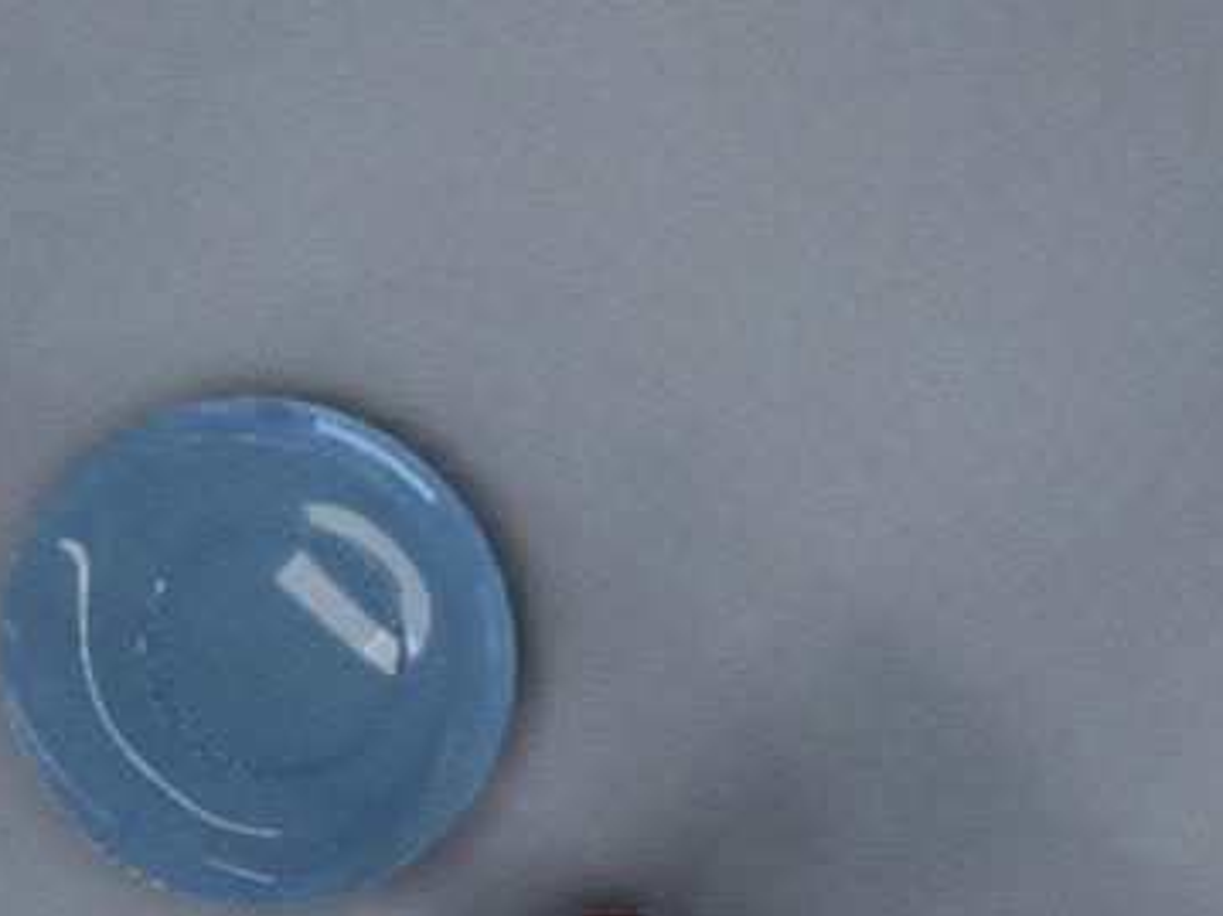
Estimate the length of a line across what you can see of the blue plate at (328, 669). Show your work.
Physical span ≈ 9.5 cm
Opposite edges: (255, 395), (255, 904)
Span in the image = 904 - 395 = 509 px
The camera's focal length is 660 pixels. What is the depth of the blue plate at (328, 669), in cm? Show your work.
Distance from the camera = focal length * physical span / span in the image = 660 * 9.5 / 509 = 12.3 cm
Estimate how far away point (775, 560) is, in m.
0.129
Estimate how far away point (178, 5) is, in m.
0.122
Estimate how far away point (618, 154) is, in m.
0.124
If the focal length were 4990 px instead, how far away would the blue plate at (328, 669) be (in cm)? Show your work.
Distance from the camera = focal length * physical span / span in the image = 4990 * 9.5 / 509 = 93.1 cm
